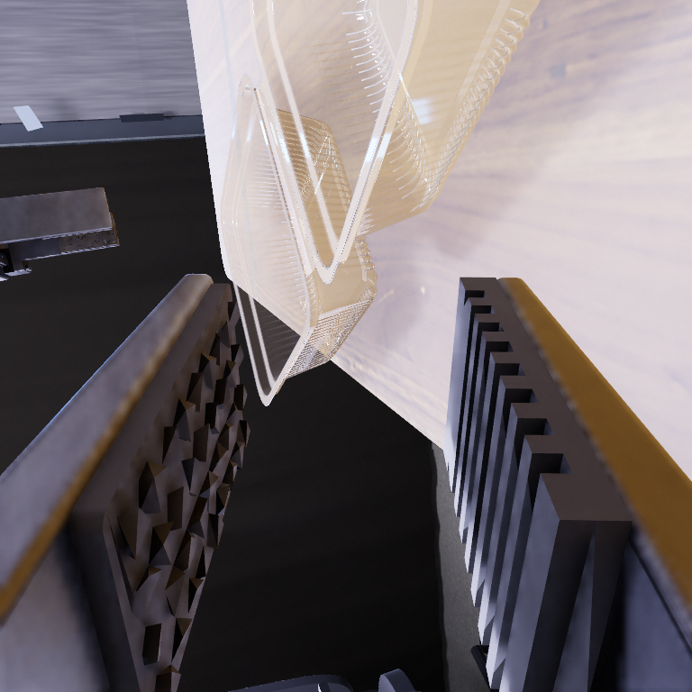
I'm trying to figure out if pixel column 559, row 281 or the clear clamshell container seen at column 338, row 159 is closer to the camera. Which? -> That would be pixel column 559, row 281.
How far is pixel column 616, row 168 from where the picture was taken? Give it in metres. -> 0.134 metres or so.
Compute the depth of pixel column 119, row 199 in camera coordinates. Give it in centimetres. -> Depth: 181.4 centimetres.
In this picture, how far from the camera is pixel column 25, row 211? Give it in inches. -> That's 13.3 inches.
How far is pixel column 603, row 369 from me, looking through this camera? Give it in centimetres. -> The camera is 14.9 centimetres from pixel column 603, row 369.
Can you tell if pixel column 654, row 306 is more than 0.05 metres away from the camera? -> Yep
